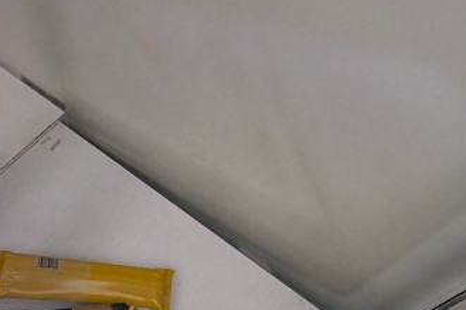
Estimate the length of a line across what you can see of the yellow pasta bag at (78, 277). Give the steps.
Real span ≈ 7.0 cm
Opposite edges: (76, 301), (80, 260)
Span in the image = √((80 − 76)² + (301 − 260)²) = 41 px
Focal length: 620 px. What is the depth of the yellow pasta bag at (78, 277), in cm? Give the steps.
Distance from the camera = focal length × real span ÷ span in the image = 620 × 7.0 ÷ 41 = 105.9 cm
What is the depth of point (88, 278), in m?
1.047
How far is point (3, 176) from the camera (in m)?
1.092
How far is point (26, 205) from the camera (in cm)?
108.8
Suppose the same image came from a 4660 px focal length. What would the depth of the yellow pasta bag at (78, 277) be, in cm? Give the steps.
Distance from the camera = focal length × real span ÷ span in the image = 4660 × 7.0 ÷ 41 = 795.6 cm
